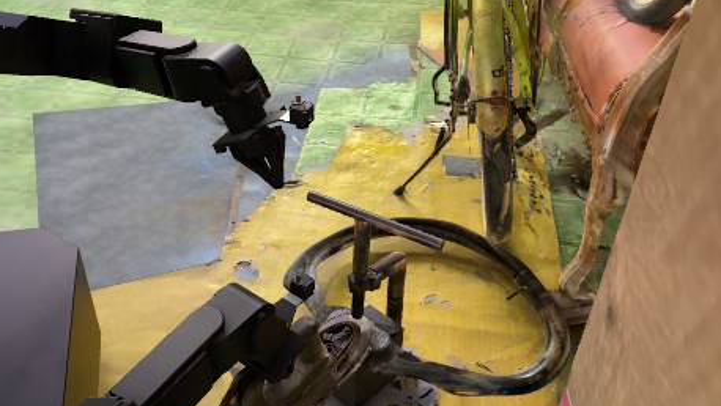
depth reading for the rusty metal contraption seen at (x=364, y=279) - 110.5 centimeters
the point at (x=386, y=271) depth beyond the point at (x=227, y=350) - 28.5 centimeters
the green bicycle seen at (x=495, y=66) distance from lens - 123.0 centimeters
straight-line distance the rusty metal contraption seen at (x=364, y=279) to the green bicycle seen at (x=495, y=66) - 42.4 centimeters
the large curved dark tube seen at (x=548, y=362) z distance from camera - 124.0 centimeters
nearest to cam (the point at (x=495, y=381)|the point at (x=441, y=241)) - The point at (x=441, y=241)
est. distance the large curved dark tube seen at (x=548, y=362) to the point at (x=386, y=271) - 33.7 centimeters
